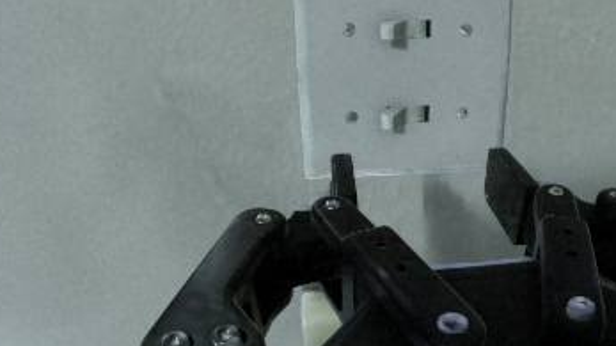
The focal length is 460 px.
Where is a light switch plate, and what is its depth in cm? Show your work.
Position in the image: (334, 112)
Endpoints: (296, 70), (509, 61)
Size in the image = √((509 − 296)² + (70 − 61)²) = 213 px
Real size ≈ 11.3 cm
Distance from the camera = focal length × real size / size in the image = 460 × 11.3 / 213 = 24.4 cm
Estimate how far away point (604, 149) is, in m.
0.26
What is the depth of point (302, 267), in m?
0.12
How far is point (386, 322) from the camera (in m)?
0.08
